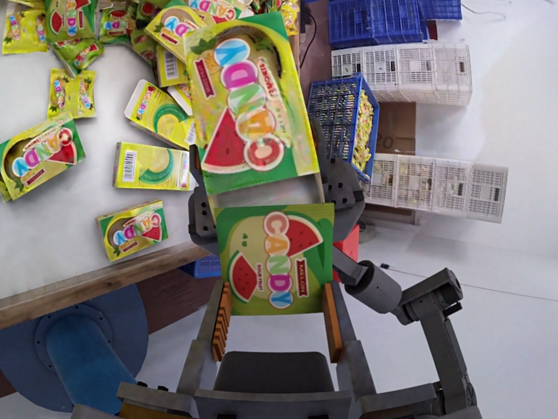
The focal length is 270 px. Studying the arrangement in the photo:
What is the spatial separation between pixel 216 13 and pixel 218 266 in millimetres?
739

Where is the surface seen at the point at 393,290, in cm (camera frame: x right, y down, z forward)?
(20.9, 14.8, 45.2)

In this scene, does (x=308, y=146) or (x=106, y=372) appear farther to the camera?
(x=106, y=372)

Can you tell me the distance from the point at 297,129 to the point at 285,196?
1.44 inches

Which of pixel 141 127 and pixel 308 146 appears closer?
pixel 308 146

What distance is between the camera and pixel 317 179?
0.137m

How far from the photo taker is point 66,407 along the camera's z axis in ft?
1.620

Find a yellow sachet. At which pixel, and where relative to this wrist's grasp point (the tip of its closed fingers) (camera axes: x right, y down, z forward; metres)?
(82, 99), offset (-0.224, -0.168, 0.103)

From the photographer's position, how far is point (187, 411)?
0.064 meters

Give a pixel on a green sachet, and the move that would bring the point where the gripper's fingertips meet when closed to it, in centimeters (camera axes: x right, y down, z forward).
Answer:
(271, 262), offset (-0.2, -1.7, -0.5)

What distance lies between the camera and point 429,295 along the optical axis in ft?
1.460

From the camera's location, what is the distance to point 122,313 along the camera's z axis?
2.253ft

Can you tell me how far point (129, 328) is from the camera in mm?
708

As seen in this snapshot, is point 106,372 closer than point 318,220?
No

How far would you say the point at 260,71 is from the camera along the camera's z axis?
123mm

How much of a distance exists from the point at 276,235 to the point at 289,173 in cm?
3.0

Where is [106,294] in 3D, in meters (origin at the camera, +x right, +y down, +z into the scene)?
(-0.492, 0.242, 0.642)

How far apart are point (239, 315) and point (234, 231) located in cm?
4.6

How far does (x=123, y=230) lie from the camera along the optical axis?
299 mm
